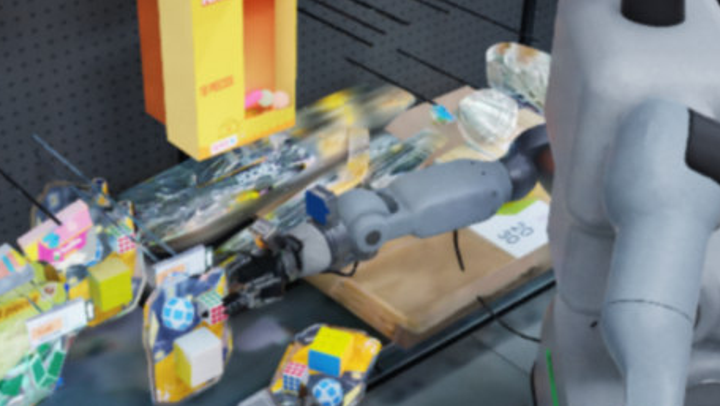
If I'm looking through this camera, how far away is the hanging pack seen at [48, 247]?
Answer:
4.5 feet
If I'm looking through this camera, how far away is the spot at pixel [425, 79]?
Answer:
7.8 feet
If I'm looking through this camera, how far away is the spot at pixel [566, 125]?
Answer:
4.5 feet
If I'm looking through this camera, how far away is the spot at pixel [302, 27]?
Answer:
6.8 feet
